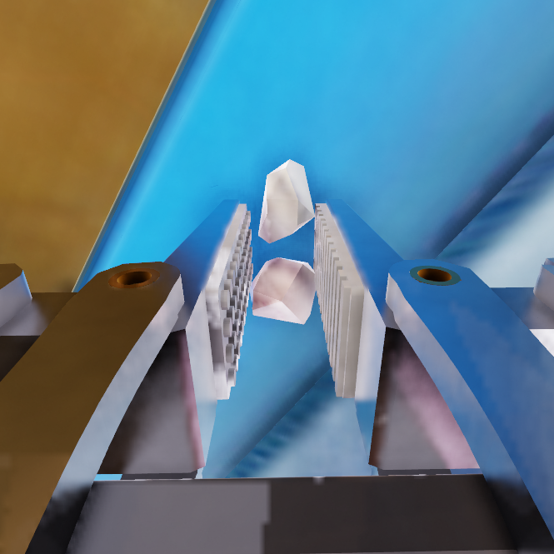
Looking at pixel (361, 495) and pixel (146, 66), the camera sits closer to pixel (361, 495).
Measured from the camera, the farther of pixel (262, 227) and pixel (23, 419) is pixel (262, 227).
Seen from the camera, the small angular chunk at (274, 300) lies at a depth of 0.106m.
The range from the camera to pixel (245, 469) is 0.179m.
